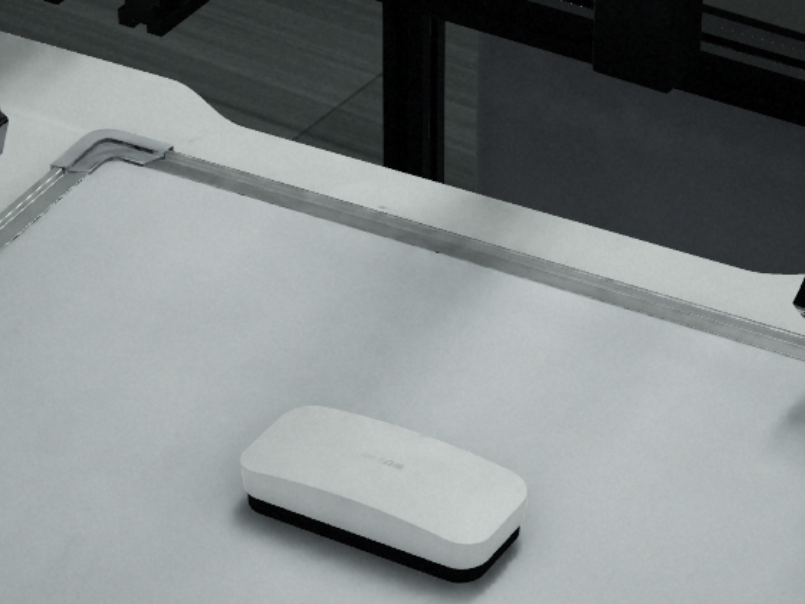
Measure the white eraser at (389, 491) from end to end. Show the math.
Actual size ≈ 13.1 cm
Opposite edges: (253, 442), (517, 537)
Apparent size = √((517 - 253)² + (537 - 442)²) = 281 px
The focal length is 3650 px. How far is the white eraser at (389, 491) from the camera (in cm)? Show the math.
Depth = focal length × actual size / apparent size = 3650 × 13.1 / 281 = 170.2 cm
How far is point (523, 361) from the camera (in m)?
1.77
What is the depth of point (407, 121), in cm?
239.3
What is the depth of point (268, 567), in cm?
163.8
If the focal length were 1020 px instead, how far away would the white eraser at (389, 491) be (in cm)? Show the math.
Depth = focal length × actual size / apparent size = 1020 × 13.1 / 281 = 47.6 cm
